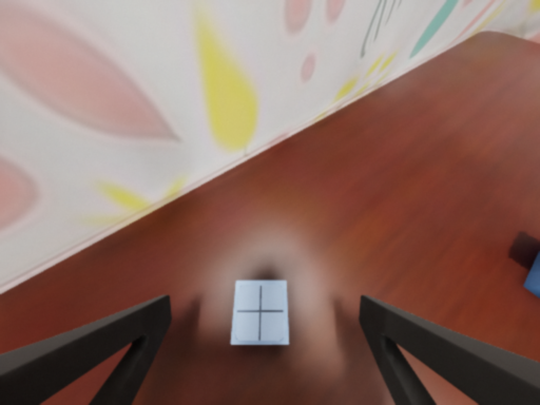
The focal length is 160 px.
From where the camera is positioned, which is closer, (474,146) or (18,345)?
(18,345)

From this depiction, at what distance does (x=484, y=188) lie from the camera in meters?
0.16

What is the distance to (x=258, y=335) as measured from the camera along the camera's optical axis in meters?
0.09

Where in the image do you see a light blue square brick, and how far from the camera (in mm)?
(261, 304), 94 mm

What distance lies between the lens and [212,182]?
0.16 m

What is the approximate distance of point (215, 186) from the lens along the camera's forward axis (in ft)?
0.52

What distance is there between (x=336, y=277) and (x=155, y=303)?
11.2 centimetres

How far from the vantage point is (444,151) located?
18.2 centimetres

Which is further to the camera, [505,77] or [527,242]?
[505,77]

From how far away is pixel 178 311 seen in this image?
0.11m

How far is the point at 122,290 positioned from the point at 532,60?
65.3cm

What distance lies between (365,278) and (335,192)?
0.246 feet

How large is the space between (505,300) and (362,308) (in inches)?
5.24

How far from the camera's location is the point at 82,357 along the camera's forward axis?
4.2cm

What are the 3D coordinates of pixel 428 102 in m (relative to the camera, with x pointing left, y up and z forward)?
(-0.215, 0.135, 0.224)

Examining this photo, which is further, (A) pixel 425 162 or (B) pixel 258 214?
(A) pixel 425 162

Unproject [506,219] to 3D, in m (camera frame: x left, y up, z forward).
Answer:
(-0.208, -0.015, 0.145)

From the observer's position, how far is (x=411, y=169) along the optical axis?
0.17 meters
